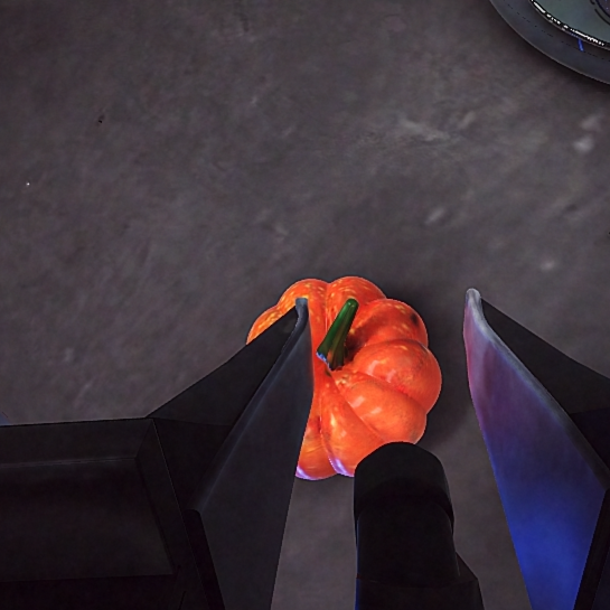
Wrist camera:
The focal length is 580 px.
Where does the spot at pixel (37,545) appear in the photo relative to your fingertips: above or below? Below
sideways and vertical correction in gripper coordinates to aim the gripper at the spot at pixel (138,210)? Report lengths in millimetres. Left 130 mm and down 44 mm
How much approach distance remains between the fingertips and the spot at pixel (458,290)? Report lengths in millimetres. 125 mm
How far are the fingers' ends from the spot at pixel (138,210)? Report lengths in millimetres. 232 mm
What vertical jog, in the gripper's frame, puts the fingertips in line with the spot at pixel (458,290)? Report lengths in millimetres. Down 60 mm
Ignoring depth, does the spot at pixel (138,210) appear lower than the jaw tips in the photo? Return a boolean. False
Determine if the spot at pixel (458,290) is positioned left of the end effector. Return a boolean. False
